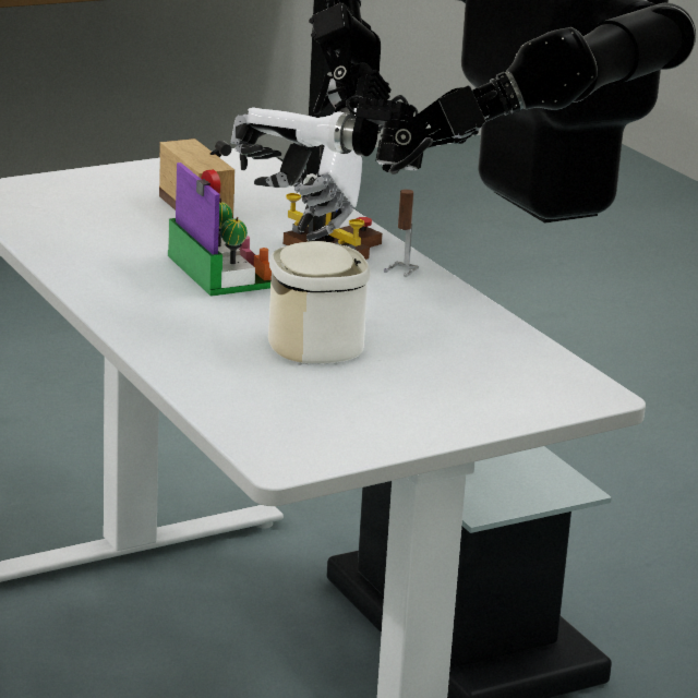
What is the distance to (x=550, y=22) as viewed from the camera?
300.6 centimetres

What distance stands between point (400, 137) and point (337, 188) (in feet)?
0.830

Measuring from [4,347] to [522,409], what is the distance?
6.719 feet

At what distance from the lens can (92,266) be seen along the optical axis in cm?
307.6

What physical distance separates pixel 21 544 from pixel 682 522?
1.243 metres

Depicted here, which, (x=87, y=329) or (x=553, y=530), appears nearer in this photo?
(x=87, y=329)

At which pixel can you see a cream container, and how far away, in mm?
(331, 300), 2754 mm

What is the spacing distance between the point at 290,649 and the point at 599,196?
3.000ft

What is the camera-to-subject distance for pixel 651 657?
3.451 meters

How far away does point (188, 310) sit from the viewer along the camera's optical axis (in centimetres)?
294.0

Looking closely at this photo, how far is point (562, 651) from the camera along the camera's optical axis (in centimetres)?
335.7

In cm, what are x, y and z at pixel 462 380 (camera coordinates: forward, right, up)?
(276.6, 15.4, -4.2)

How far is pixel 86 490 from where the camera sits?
12.775ft

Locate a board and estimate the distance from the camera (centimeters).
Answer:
(201,220), 300.6 centimeters

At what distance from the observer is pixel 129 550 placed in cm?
364.5

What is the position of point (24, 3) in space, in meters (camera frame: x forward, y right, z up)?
(4.421, -0.700, 0.745)

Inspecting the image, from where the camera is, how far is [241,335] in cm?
286.7

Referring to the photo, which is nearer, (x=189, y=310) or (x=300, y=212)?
(x=189, y=310)

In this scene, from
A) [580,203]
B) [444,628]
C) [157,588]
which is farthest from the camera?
[157,588]
